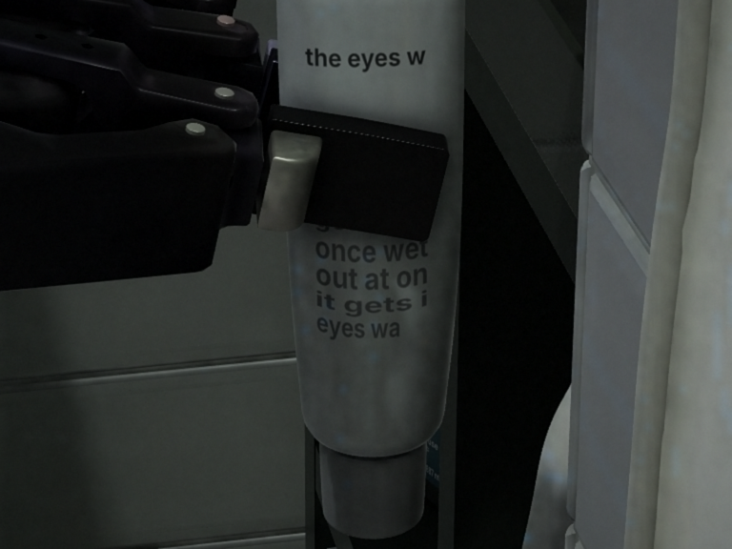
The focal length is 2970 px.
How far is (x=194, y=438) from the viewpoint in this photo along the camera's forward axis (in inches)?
41.52

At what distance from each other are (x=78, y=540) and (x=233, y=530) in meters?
0.056

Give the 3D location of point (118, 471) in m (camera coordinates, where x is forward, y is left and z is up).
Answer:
(1.055, 0.088, -0.070)

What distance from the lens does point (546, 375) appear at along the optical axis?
0.793 m

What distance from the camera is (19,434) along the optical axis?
1039mm

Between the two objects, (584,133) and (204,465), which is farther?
(204,465)

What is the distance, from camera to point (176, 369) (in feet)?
3.417

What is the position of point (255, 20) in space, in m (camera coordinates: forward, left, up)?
(0.983, 0.036, 0.084)

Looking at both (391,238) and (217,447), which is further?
(217,447)

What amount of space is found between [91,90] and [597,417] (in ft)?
0.413

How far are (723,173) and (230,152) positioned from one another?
0.773 ft

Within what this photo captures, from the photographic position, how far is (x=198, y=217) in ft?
1.847

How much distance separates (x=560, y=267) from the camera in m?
0.778

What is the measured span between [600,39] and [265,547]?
61.4cm

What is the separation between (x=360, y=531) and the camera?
0.638 metres

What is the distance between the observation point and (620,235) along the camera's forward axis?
490 mm

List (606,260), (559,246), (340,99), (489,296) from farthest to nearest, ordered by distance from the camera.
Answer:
(489,296) → (559,246) → (340,99) → (606,260)

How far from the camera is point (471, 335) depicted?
2.566 ft

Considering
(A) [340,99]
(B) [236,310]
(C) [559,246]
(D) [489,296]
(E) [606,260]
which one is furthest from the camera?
(B) [236,310]

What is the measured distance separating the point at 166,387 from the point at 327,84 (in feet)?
1.518

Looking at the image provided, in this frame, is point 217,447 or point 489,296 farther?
point 217,447

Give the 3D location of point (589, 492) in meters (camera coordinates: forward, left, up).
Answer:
(0.525, -0.040, -0.039)

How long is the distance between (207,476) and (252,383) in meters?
0.040
